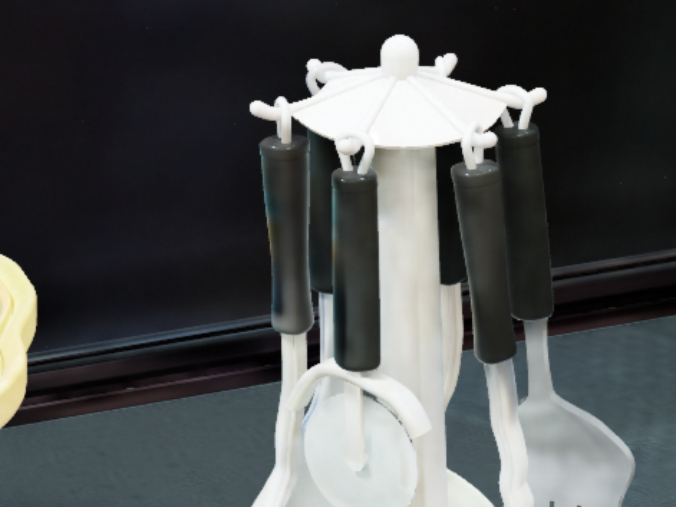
which one closer to camera, the spot at pixel <9, 158> or the spot at pixel <338, 441>?
spot at pixel <338, 441>
What depth would a depth sensor at the camera report for the spot at pixel <293, 158>? Report lengths in millimeters. Leave out the unit.
1016
How far is the spot at pixel <603, 497> located from the kitchen utensil at <350, 456>? Report lengths in millimeters. Leave out the unit.
92
How far does the spot at pixel <293, 158> sit from the spot at pixel <327, 285>? Report lengths in millimeters. Leave out the unit.
60
How far back from the lens is the kitchen utensil at <350, 456>? Report lengths in millimeters. Leave out the unit.
1021
Less than 2000 millimeters from the camera: is that where the spot at pixel <317, 52> is? Answer yes or no.
yes
